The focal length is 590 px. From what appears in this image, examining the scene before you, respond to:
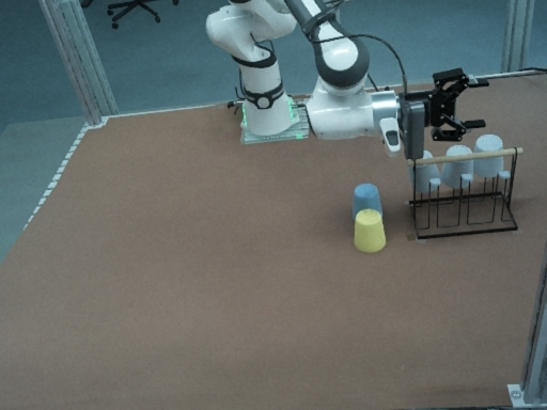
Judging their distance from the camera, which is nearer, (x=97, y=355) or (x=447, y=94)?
(x=447, y=94)

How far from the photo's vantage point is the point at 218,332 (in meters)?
1.26

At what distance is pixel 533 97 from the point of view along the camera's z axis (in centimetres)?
178.4

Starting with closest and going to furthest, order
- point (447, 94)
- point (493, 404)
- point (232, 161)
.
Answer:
point (493, 404), point (447, 94), point (232, 161)

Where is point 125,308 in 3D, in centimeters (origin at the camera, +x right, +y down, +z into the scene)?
(-34.1, 23.8, 135.9)

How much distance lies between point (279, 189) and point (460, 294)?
0.58 m

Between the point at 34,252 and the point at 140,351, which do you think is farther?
the point at 34,252

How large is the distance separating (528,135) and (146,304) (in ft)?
3.69

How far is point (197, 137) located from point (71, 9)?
27.55 inches

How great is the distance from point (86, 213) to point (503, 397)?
117.6cm

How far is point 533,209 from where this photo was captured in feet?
4.61

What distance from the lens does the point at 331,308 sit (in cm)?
126.5

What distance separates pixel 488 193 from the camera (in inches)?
57.53

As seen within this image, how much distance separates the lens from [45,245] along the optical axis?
1588mm

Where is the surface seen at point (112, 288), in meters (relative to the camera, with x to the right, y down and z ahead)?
(-0.386, 0.201, 1.415)

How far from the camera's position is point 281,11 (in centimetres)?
120.4

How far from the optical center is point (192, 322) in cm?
129.3
